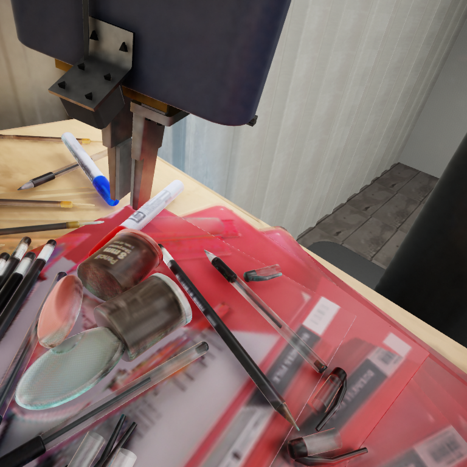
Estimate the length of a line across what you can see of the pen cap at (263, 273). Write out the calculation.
Actual size ~ 3.2 cm
Endpoints: (243, 278), (281, 270)
Size in the image = sqrt((281 - 243)**2 + (278 - 270)**2) = 39 px
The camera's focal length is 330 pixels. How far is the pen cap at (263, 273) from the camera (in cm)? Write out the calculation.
Depth = focal length * actual size / size in the image = 330 * 3.2 / 39 = 27.1 cm
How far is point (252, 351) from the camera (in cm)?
21.5
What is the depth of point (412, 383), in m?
0.212
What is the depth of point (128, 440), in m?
0.166
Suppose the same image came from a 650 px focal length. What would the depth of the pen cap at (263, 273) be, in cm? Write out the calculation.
Depth = focal length * actual size / size in the image = 650 * 3.2 / 39 = 53.3 cm
